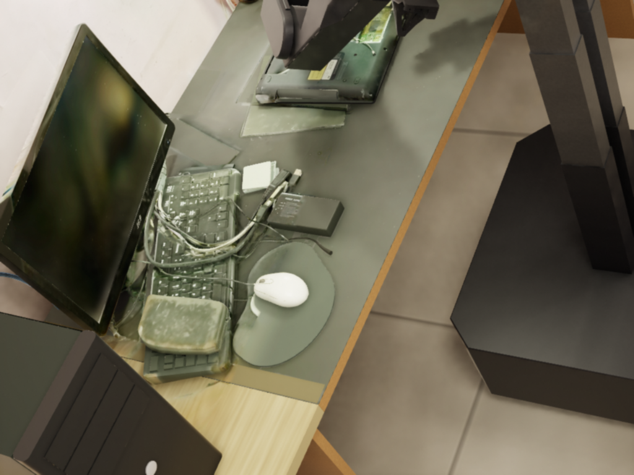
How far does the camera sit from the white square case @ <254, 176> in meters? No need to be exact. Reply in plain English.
From where the picture was taken, the white square case @ <254, 176> is about 1.9 meters away.
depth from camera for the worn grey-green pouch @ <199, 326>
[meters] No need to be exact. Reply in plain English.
The worn grey-green pouch @ <199, 326> appears at a camera distance of 1.7 meters.
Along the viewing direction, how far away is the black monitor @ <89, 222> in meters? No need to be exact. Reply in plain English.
From the viewpoint of this photo, the black monitor @ <89, 222> is 1.7 meters away.
